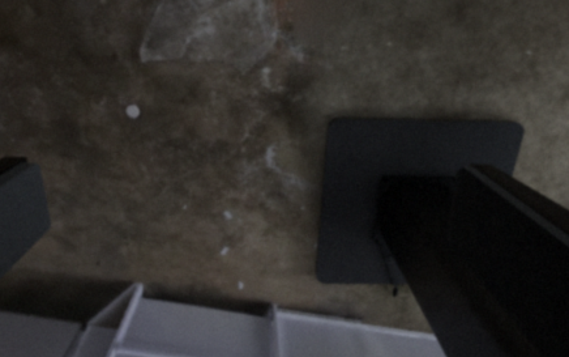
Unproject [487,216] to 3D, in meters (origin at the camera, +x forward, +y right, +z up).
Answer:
(0.069, 0.034, -0.006)

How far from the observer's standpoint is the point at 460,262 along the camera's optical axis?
72.1 cm

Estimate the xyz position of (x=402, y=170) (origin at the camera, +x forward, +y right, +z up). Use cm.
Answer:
(103.0, 30.0, 2.0)

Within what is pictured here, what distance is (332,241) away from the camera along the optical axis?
110.3 cm

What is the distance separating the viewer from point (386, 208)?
3.401ft

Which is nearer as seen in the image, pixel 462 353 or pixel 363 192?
pixel 462 353

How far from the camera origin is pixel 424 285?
804 millimetres

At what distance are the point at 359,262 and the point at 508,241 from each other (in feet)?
3.64

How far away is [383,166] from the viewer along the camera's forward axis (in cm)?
102.3

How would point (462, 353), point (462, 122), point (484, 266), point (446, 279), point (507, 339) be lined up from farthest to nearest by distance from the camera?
point (462, 122)
point (446, 279)
point (462, 353)
point (507, 339)
point (484, 266)

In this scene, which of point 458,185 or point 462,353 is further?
point 462,353

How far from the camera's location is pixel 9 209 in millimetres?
65

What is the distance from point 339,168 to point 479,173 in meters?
0.95

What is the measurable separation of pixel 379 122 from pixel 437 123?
0.14 metres

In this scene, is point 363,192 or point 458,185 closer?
point 458,185

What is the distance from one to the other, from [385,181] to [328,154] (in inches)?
6.33

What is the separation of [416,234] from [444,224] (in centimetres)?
6.1

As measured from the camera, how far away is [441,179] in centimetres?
103.3

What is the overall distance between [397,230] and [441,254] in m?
0.21

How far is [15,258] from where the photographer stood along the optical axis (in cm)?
6.7

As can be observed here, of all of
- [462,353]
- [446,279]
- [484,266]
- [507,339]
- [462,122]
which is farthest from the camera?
[462,122]

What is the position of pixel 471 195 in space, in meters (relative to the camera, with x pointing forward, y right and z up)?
(0.074, 0.034, -0.003)

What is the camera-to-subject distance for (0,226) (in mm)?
63
